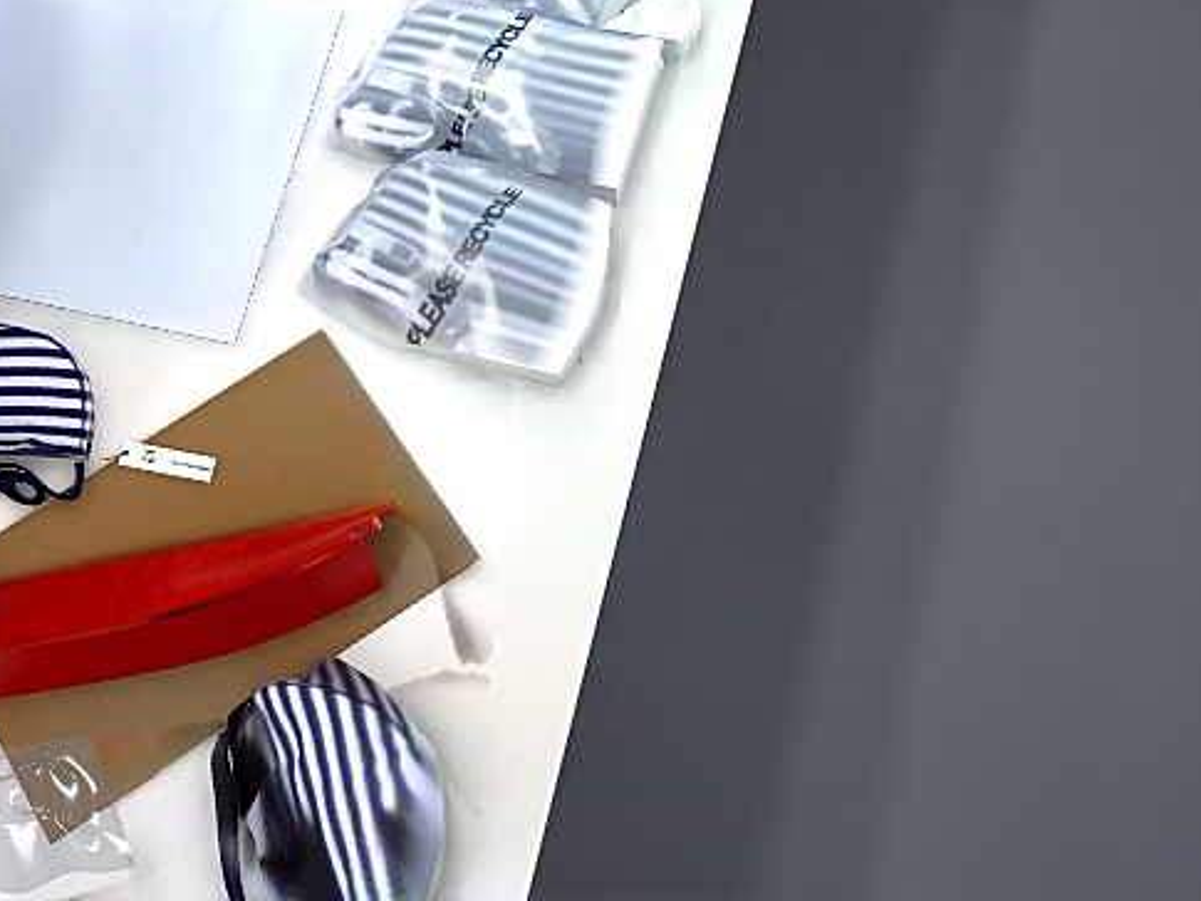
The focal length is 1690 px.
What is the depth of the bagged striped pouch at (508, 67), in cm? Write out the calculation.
True size ≈ 35.5 cm
Edge pixels: (371, 43), (653, 94)
Apparent size = √((653 − 371)² + (94 − 43)²) = 287 px
Distance = focal length × true size / apparent size = 1690 × 35.5 / 287 = 209.0 cm
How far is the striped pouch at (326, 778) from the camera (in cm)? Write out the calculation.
True size ≈ 26.1 cm
Edge pixels: (212, 778), (445, 778)
Apparent size = 445 − 212 = 233 px
Distance = focal length × true size / apparent size = 1690 × 26.1 / 233 = 189.3 cm
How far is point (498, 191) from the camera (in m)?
2.027
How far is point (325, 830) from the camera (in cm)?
180.1
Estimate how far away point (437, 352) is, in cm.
202.5
